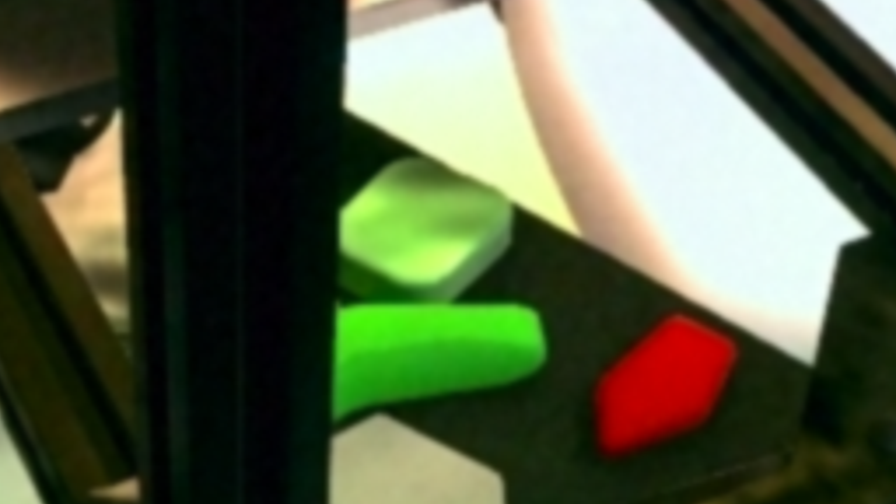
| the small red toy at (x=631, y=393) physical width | 0.026 m. |
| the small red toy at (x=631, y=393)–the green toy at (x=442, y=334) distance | 0.055 m. |
